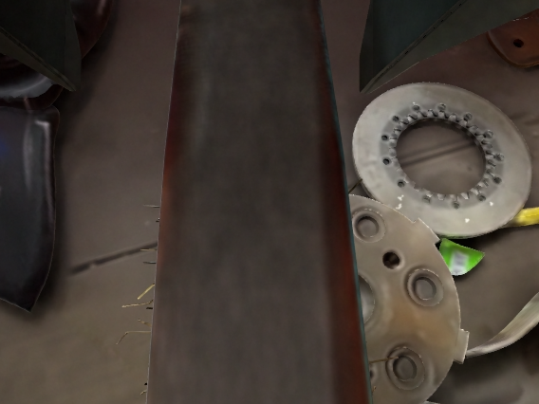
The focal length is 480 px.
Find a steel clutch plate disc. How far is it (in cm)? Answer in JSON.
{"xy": [510, 171], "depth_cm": 28.7}
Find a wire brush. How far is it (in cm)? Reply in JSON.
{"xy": [272, 227], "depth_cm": 9.1}
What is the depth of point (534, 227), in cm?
28.3
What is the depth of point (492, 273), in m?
0.272
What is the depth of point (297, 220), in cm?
9.2
